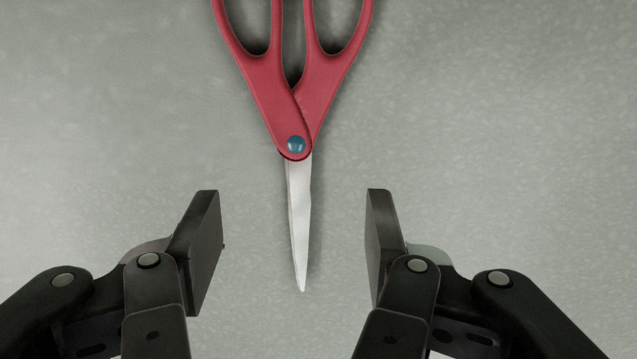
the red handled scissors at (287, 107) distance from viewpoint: 0.22 metres
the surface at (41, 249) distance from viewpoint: 0.27 metres
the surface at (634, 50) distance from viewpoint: 0.22 metres
